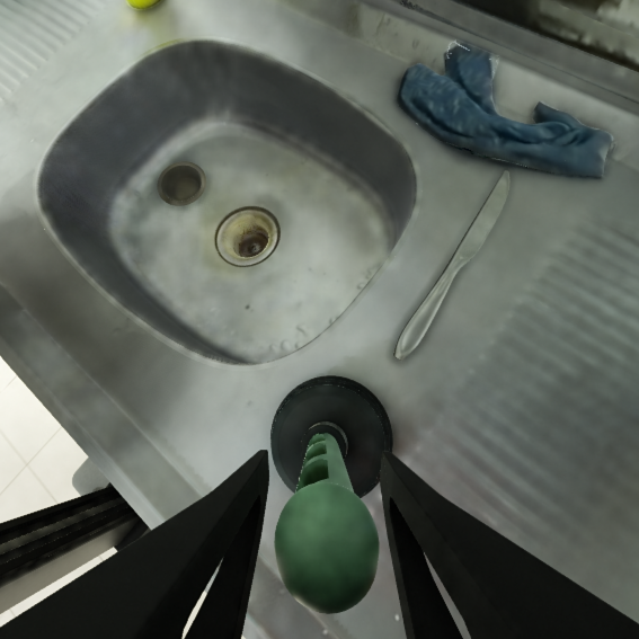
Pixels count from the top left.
How far does the camera sit from the blue cloth @ column 470, row 76?
1) 17.5 cm
2) 28.9 cm
3) 10.6 cm
2) 28.9 cm

how far point column 537, row 88 from the blue cloth @ column 470, row 76
1) 6.0 cm
2) 2.8 cm
1) 6.0 cm

Quick one: the steel table knife @ column 426, row 314 or point column 537, row 88, which is farther out from the camera?
1) the steel table knife @ column 426, row 314
2) point column 537, row 88
2) point column 537, row 88

Order the steel sink basin @ column 204, row 276 and point column 268, row 387 by distance to the camera: which is closest?
1) point column 268, row 387
2) the steel sink basin @ column 204, row 276
1) point column 268, row 387

